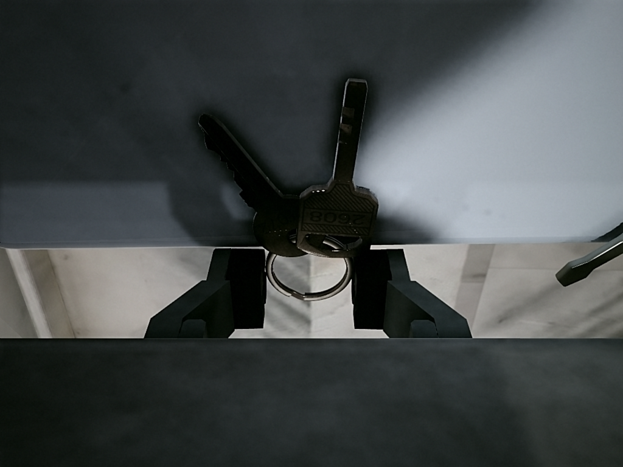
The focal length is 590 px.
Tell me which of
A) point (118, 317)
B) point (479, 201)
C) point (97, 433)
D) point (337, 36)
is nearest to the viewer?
point (97, 433)

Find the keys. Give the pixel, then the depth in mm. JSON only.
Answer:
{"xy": [337, 207], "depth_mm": 153}

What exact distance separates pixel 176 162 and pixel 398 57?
6.0 centimetres

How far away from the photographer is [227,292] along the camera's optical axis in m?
0.158

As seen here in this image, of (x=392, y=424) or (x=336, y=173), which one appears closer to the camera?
(x=392, y=424)

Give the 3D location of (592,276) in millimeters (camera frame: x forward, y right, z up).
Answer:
(1173, 559, -86)

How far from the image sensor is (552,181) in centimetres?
15.2

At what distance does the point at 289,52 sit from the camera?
13.1 cm

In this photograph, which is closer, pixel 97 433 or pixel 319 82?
pixel 97 433

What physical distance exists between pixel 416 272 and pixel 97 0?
1.077m

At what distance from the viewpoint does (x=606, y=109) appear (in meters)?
0.140

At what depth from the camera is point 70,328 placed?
1253 mm

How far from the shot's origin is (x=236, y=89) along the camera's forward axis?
137 mm

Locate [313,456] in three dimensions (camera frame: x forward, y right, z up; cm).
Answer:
(10.2, 0.0, -3.9)

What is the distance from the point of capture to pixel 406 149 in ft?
0.481

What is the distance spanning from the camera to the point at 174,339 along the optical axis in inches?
5.01

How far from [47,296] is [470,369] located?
3.801 feet

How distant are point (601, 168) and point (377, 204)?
0.188ft
